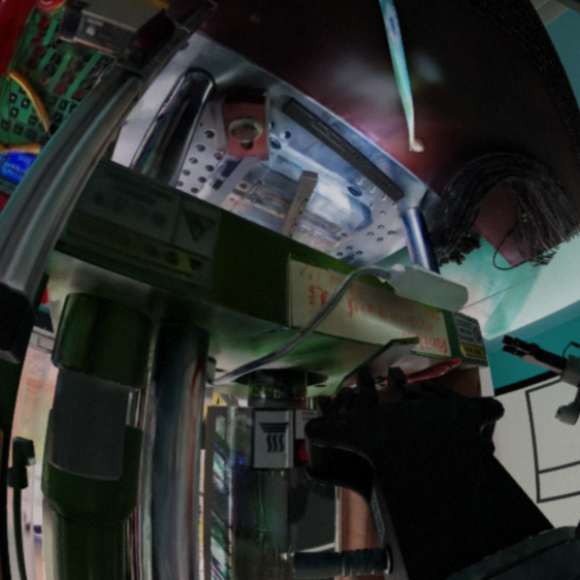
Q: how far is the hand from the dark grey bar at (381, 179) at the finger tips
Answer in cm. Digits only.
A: 29
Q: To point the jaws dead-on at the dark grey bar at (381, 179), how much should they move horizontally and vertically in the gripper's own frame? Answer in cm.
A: right 6, up 17
